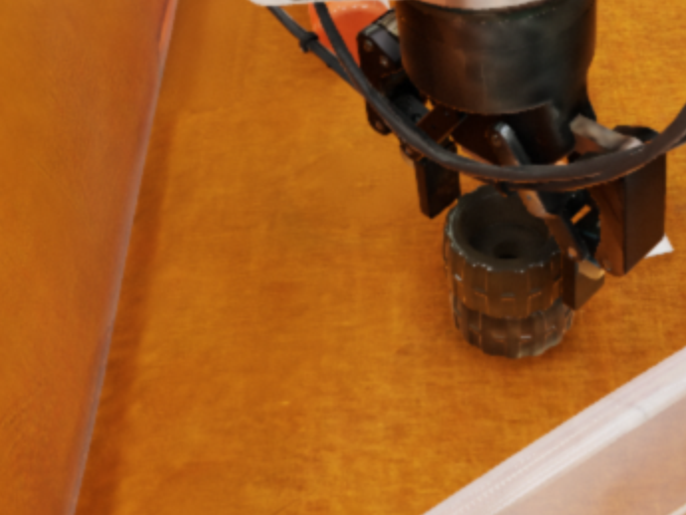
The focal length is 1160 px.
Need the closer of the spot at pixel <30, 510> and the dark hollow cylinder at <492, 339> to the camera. The spot at pixel <30, 510>
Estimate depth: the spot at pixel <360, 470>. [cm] 52.4 cm
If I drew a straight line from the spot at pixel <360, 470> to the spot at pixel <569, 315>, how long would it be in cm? 12.3 cm
